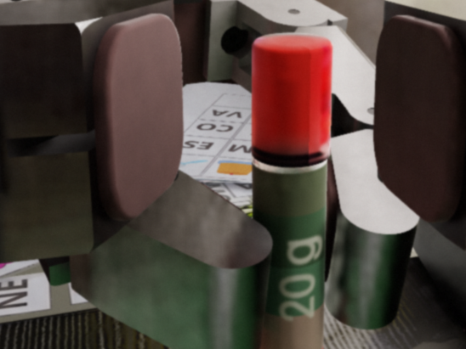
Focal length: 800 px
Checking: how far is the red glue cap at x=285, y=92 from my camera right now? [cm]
It's 18.7 cm away.
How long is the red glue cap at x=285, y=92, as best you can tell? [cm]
That's around 3.3 cm.
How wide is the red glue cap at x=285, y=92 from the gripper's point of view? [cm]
Probably around 1.9 cm.
